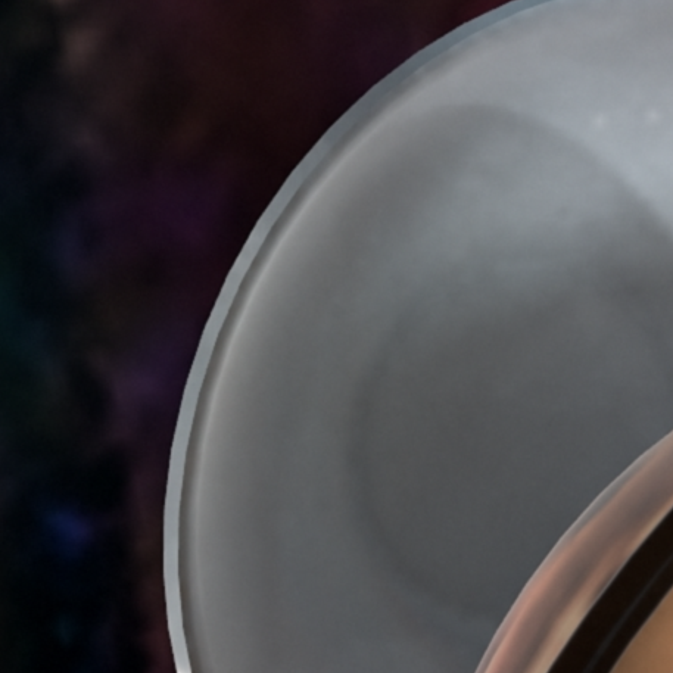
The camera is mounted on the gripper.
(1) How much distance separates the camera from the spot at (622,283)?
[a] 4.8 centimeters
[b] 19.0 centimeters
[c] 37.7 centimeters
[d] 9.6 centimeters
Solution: b
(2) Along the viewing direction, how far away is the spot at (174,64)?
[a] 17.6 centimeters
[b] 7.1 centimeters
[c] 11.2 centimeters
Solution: a
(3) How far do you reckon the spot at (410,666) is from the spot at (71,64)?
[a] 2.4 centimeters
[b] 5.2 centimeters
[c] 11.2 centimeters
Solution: c
